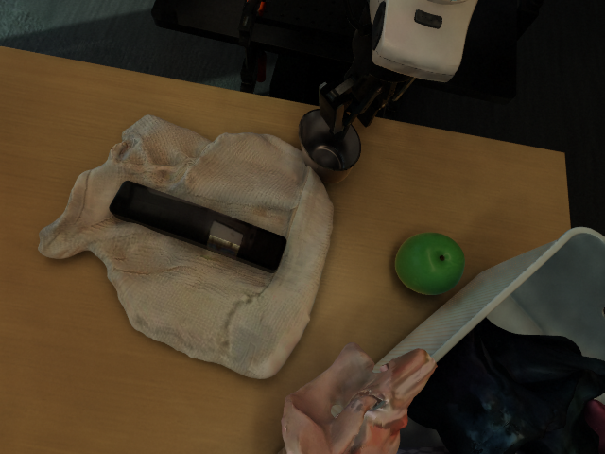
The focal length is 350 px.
the black box at <267, 257> camera depth:
419 millimetres
the spot at <230, 81> camera depth:
1403 millimetres
the peach cloth at <301, 423> camera depth:
256 millimetres
the green apple at <421, 257> camera depth:
407 millimetres
the spot at <536, 372> camera depth:
308 millimetres
the spot at <240, 103> camera depth:
524 millimetres
